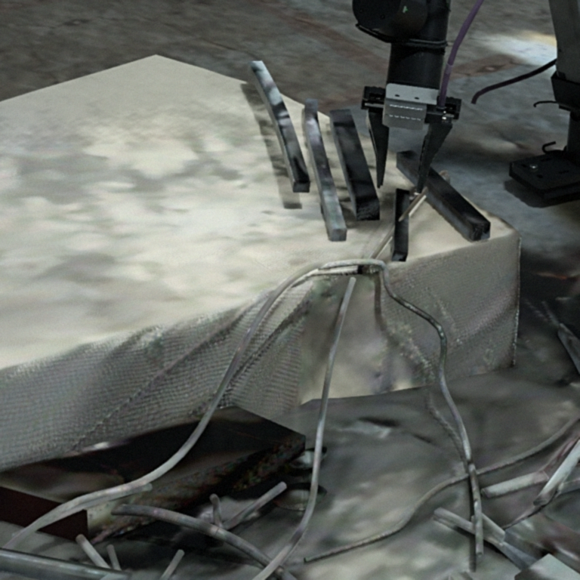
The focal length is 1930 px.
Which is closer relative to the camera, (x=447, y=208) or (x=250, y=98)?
(x=447, y=208)

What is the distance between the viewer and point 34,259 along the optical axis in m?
1.99

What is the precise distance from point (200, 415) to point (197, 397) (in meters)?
0.02

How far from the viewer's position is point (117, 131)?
2.28 meters

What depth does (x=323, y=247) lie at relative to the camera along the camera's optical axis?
2.02 meters

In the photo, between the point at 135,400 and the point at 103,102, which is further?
the point at 103,102

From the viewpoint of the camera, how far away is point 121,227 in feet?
6.74

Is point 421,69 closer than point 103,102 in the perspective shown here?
Yes

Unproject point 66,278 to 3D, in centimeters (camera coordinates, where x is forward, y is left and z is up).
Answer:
(195.4, 22.6, 1.2)

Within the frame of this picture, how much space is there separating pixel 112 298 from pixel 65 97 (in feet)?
1.71

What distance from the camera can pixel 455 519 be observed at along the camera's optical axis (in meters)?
1.82

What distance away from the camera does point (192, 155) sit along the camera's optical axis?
2219mm

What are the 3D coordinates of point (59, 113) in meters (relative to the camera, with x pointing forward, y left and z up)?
(2.320, 0.278, 0.212)

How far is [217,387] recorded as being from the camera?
6.329ft

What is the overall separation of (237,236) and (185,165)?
0.19m

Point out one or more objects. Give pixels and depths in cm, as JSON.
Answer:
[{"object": "thin scrap rod", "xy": [575, 451], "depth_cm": 191.6}, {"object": "long thin cord", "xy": [209, 529], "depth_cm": 176.7}]

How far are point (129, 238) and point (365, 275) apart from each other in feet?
0.84

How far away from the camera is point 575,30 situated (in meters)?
2.29
